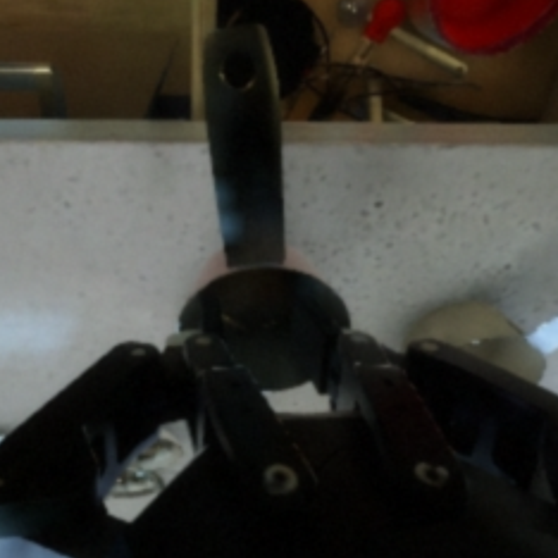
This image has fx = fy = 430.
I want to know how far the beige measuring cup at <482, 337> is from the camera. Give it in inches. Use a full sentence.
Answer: The beige measuring cup at <482, 337> sits 8.3 inches from the camera.
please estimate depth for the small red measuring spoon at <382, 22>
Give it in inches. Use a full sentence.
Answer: The range from the camera to the small red measuring spoon at <382, 22> is 11.3 inches.
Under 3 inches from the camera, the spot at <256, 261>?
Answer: nope
